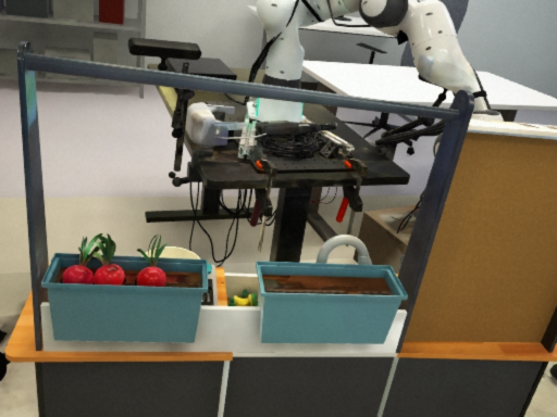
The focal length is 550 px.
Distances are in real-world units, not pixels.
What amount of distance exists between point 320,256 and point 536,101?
2142 mm

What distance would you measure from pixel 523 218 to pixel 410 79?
187.7 cm

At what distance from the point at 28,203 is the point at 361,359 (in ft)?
2.194

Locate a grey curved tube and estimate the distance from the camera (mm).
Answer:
(355, 241), 1030 mm

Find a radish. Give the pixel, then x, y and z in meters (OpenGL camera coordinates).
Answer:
(155,278), at (-0.206, -0.117, -0.920)

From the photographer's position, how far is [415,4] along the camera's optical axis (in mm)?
1319

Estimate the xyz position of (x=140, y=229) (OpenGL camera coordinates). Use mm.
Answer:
(-627, -97, -2513)

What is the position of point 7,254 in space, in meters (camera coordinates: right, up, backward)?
(-1.081, -0.184, -2.196)

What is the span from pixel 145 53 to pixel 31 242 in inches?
23.40

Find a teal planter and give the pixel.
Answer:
(285, 313)

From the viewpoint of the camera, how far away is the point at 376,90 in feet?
8.032

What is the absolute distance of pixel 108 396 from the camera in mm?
1029

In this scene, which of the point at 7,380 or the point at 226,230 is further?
the point at 226,230

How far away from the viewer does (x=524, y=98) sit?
2.739m

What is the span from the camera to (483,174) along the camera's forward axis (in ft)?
3.166

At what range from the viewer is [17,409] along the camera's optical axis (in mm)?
1539

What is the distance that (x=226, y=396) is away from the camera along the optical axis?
1.074 meters

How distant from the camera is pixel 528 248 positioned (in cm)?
105.5

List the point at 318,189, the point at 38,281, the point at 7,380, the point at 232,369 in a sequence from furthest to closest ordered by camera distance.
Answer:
the point at 318,189
the point at 7,380
the point at 232,369
the point at 38,281

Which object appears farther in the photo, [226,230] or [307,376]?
[226,230]
